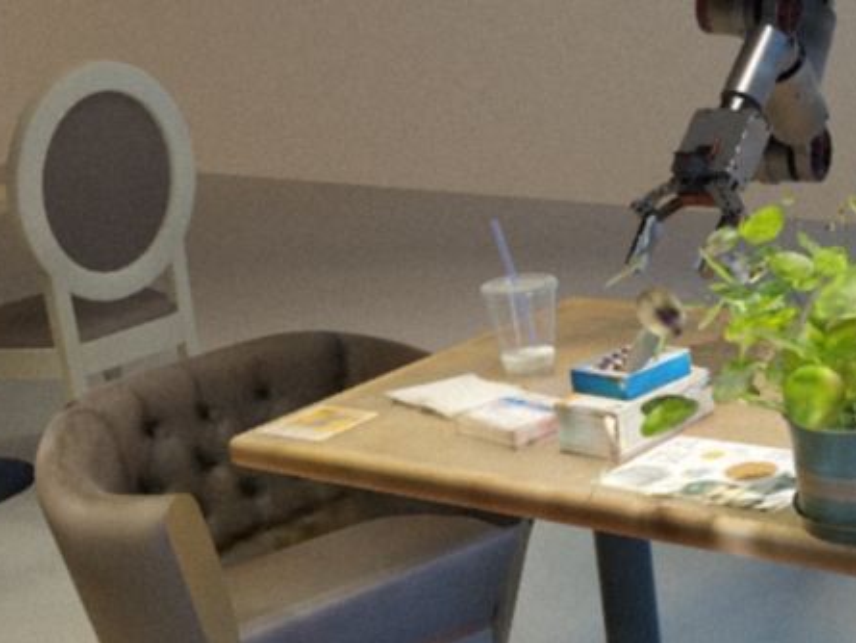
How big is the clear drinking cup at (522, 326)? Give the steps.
Physical span ≈ 9.8 cm
Edges: (519, 298), (528, 377)
Span in the image = √((528 − 519)² + (377 − 298)²) = 80 px
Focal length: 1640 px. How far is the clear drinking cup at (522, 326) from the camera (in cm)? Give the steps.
Distance from the camera = focal length × physical span / span in the image = 1640 × 9.8 / 80 = 200.9 cm
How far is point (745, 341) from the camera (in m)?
1.33
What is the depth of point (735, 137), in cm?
176.8
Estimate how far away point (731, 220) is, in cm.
173.7
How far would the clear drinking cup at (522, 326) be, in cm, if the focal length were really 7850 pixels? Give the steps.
Distance from the camera = focal length × physical span / span in the image = 7850 × 9.8 / 80 = 961.6 cm
